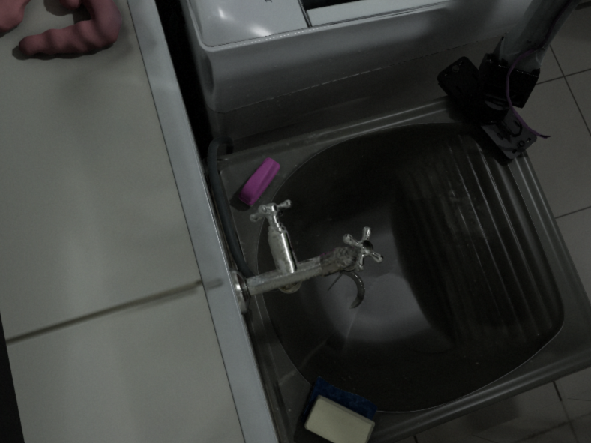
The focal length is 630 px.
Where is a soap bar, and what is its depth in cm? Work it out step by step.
Location: (319, 418)
Edges: (310, 410), (368, 439)
Size in the image = √((368 - 310)² + (439 - 410)²) = 65 px
Actual size ≈ 9.4 cm
Distance = focal length · actual size / size in the image = 630 · 9.4 / 65 = 91.1 cm
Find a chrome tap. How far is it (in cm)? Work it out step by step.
Location: (282, 246)
Edges: (273, 219), (299, 286)
Size in the image = √((299 - 273)² + (286 - 219)²) = 72 px
Actual size ≈ 9.3 cm
Distance = focal length · actual size / size in the image = 630 · 9.3 / 72 = 81.4 cm
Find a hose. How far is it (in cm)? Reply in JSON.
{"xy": [214, 143], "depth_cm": 105.9}
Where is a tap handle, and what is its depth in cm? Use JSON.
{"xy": [271, 208], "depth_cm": 78.8}
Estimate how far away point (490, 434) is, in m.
1.735
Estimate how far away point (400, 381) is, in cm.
109.1
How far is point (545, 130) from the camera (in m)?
2.113
